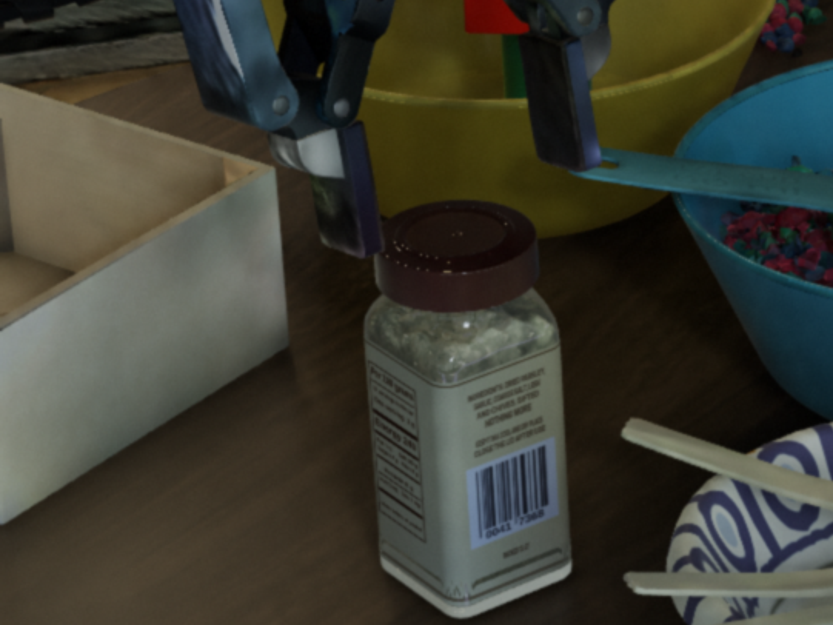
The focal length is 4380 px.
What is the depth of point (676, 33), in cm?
149.0
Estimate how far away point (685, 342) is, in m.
1.36
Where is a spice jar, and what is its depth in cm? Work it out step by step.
Position in the image: (465, 545)
Endpoints: (372, 459), (564, 448)
Apparent size = √((564 − 372)² + (459 − 448)²) = 192 px
Physical size ≈ 5.4 cm
Distance from the camera = focal length × physical size / apparent size = 4380 × 5.4 / 192 = 123.2 cm
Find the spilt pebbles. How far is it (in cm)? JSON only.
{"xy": [782, 40], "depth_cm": 154.9}
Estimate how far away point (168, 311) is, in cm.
131.1
